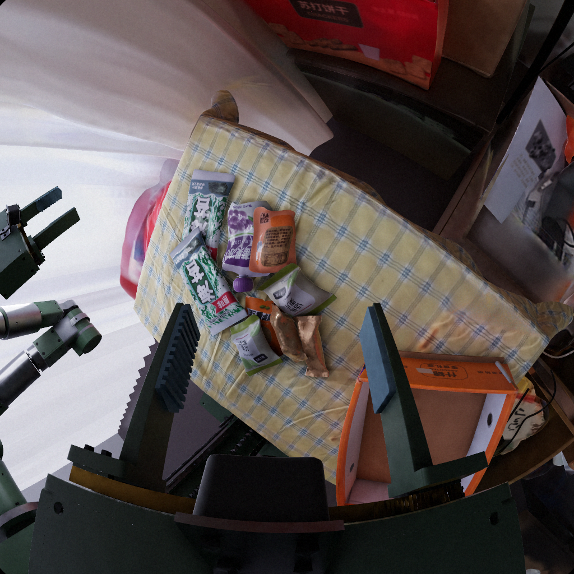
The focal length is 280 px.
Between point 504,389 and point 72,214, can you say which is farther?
point 72,214

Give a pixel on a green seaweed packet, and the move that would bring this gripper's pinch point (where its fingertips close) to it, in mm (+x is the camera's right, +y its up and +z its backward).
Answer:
[213, 190], offset (-100, 155, -235)

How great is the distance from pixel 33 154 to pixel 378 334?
0.56m

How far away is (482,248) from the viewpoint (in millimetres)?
412

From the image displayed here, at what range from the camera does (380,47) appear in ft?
1.03

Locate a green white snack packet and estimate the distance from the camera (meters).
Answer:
[294, 281], 0.333 meters

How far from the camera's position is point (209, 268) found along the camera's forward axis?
0.39m

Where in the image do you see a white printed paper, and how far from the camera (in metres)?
(538, 148), 0.289 metres

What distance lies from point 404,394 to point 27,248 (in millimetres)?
452

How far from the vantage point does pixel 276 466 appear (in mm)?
45

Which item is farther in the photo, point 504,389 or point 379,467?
point 379,467

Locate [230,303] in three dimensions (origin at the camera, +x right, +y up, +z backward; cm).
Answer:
(-7.9, -2.3, -38.1)

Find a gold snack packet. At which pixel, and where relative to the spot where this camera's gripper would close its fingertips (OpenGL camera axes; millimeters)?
(294, 347), offset (14, -60, -212)

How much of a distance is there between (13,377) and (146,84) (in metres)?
0.58

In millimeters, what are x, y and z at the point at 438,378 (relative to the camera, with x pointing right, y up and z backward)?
(158, -95, -248)

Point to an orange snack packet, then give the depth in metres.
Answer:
(272, 253), 0.337 metres

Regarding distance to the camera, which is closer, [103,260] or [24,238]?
[24,238]

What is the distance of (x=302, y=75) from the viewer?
22.44 inches

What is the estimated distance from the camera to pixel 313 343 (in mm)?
339

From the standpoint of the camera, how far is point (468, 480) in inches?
9.90

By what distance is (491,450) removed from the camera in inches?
8.49

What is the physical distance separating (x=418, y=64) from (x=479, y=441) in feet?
1.85
